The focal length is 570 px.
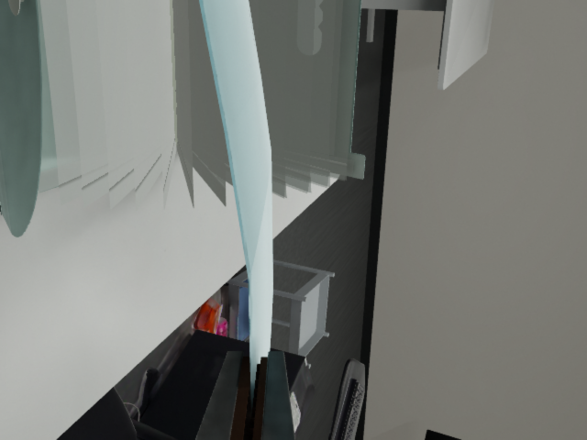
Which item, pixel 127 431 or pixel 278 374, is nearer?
pixel 278 374

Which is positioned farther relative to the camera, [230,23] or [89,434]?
[89,434]

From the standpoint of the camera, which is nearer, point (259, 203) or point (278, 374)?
point (278, 374)

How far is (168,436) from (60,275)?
2.478 feet

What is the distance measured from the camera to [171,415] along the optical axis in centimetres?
199.8

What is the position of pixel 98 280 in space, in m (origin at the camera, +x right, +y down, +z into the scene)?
(-0.210, 0.066, 0.618)

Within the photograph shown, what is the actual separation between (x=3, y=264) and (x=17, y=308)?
0.048m

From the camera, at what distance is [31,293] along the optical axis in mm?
534

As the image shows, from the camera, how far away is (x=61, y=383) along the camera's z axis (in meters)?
0.592

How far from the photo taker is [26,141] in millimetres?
339

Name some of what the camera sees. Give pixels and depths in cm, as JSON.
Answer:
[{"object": "light blue paper sheet", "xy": [237, 98], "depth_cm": 15.2}]

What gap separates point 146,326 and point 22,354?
0.192m

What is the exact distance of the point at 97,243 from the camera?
0.606 metres

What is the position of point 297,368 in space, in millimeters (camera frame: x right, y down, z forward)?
(15, 532, 2060)

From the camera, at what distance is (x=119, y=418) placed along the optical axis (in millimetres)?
1123

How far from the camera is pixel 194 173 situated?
29.83 inches

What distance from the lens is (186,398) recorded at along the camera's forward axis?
203.9 cm

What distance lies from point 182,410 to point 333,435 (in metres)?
0.598
